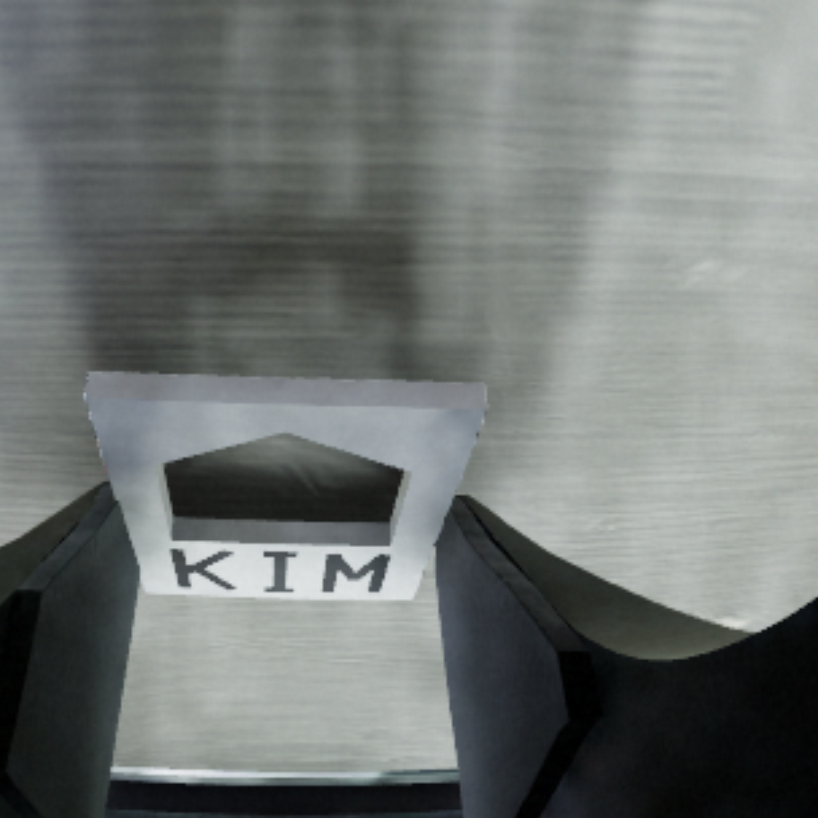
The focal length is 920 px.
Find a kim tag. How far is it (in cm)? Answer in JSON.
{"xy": [426, 437], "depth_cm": 11.3}
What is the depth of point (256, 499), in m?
0.153
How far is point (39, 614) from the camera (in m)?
0.088
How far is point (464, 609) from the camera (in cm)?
12.2
